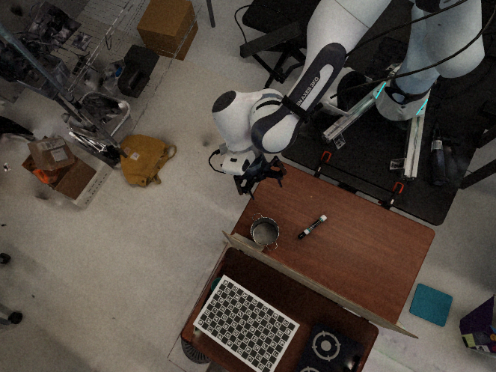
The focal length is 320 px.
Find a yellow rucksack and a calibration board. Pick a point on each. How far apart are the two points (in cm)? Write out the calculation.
Yellow rucksack: at (140, 150), depth ≈ 213.8 cm
Calibration board: at (236, 308), depth ≈ 110.0 cm
Difference across the image ≈ 91.0 cm
Depth difference = 213.8 - 110.0 = 103.8 cm
Distance = sqrt(difference across the image^2 + depth difference^2) = sqrt(91.0^2 + 103.8^2) = 138.0 cm
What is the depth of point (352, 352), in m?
1.073
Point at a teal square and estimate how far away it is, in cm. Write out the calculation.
Pixel: (432, 305)
Opposite edges: (425, 319), (437, 290)
Apparent span = sqrt((437 - 425)^2 + (319 - 290)^2) = 31 px
Actual span ≈ 16.7 cm
Distance = focal length * actual span / apparent span = 320 * 16.7 / 31 = 172.4 cm
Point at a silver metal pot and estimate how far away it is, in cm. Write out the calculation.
Pixel: (265, 234)
Opposite edges: (262, 246), (266, 217)
Apparent span = sqrt((266 - 262)^2 + (246 - 217)^2) = 29 px
Actual span ≈ 10.5 cm
Distance = focal length * actual span / apparent span = 320 * 10.5 / 29 = 115.9 cm
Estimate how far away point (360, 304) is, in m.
1.038
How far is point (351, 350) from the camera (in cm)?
107.5
